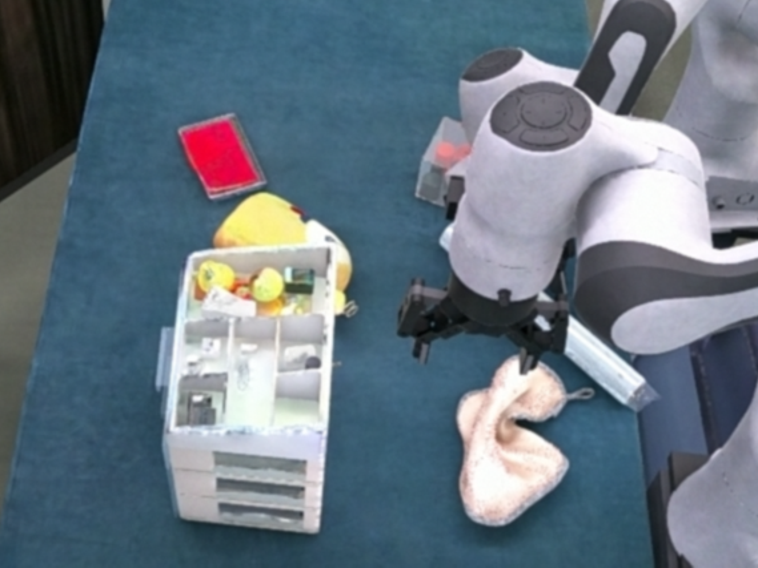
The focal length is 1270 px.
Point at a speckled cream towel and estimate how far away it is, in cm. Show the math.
Position in the image: (496, 407)
Edges: (457, 424), (568, 462)
Size in the image = sqrt((568 - 457)^2 + (462 - 424)^2) = 117 px
True size ≈ 13.2 cm
Depth = focal length * true size / size in the image = 1270 * 13.2 / 117 = 143.3 cm
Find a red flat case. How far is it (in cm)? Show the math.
Position in the image: (225, 140)
Edges: (194, 170), (250, 145)
Size in the image = sqrt((250 - 194)^2 + (170 - 145)^2) = 61 px
True size ≈ 8.3 cm
Depth = focal length * true size / size in the image = 1270 * 8.3 / 61 = 172.8 cm
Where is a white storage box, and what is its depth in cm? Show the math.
Position in the image: (235, 471)
Edges: (231, 523), (262, 246)
Size in the image = sqrt((262 - 231)^2 + (523 - 246)^2) = 279 px
True size ≈ 29.9 cm
Depth = focal length * true size / size in the image = 1270 * 29.9 / 279 = 136.1 cm
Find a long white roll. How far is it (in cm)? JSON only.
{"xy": [602, 366], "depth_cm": 147.8}
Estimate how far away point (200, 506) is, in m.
1.322
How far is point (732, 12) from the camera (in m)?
1.429
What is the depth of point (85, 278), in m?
1.532
